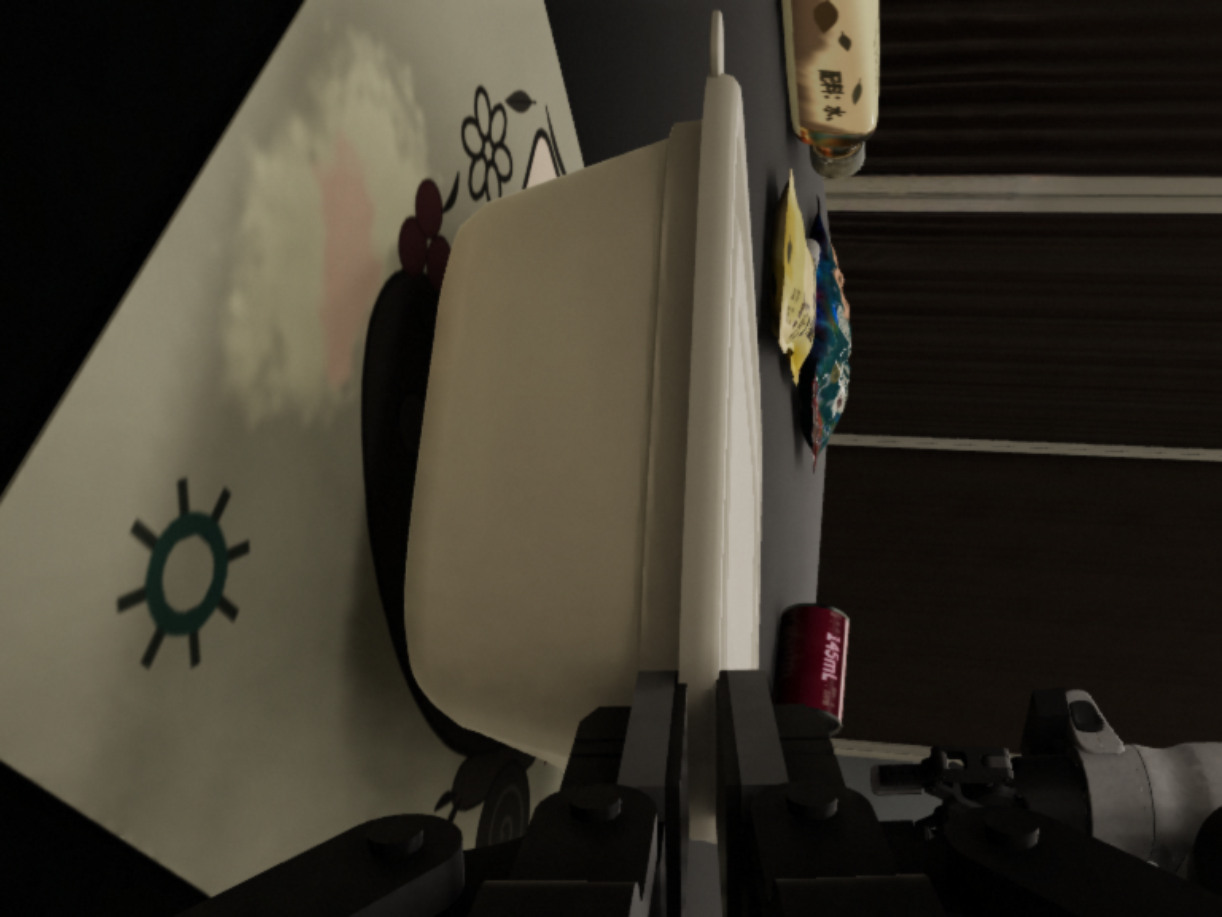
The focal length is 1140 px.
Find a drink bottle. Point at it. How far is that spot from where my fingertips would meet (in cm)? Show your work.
Where the fingertips would meet: pixel (701, 759), depth ≈ 15.0 cm
Drink bottle: pixel (836, 89), depth ≈ 74.9 cm
Forward = object depth - fingertip depth = 74.9 - 15.0 = 59.9 cm
Right of the fingertips ≈ 8.1 cm
Down from the fingertips ≈ -28.2 cm
Total distance = √(forward² + right² + down²) = √(59.9² + 8.1² + (-28.2)²) = 66.7 cm
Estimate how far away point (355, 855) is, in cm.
10.3
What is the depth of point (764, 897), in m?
0.099
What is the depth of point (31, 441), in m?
0.121
